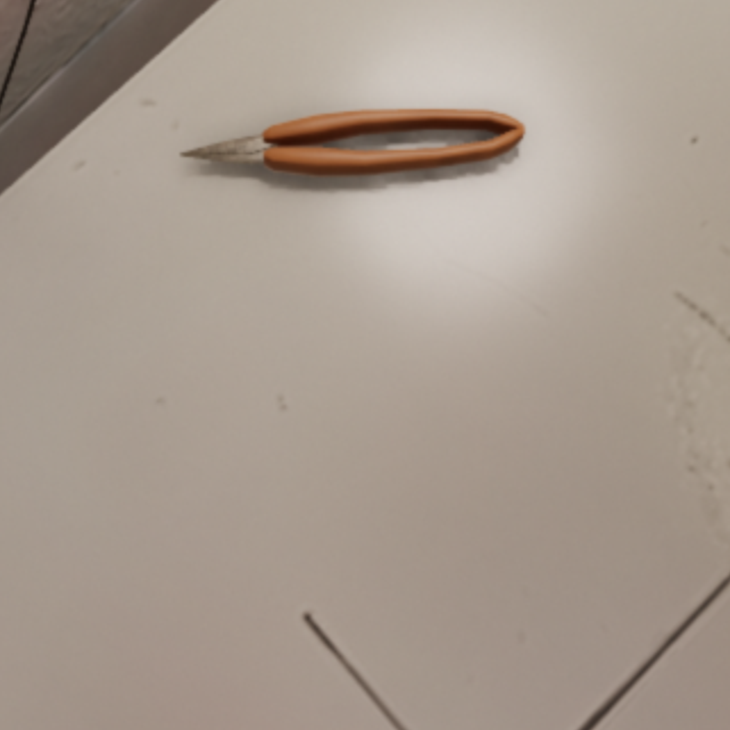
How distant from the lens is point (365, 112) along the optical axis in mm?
256

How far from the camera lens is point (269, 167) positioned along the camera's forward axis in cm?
25.7

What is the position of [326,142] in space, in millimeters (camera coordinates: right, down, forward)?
(-12, -72, 262)

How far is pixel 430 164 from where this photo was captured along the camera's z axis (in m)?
0.258

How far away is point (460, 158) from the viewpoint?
0.257 m

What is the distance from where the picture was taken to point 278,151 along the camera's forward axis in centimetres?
25.3

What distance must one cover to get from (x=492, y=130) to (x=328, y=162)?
2.05 inches

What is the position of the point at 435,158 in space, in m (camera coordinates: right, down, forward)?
(0.021, -0.064, 0.255)

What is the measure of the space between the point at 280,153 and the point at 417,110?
0.044 meters

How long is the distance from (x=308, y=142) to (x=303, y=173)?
10 mm

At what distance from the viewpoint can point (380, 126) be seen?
0.847ft

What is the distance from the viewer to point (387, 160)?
254mm

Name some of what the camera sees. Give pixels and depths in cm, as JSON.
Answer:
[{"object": "small orange handled scissors", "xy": [274, 139], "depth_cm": 25.5}]

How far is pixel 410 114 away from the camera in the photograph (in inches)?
10.12
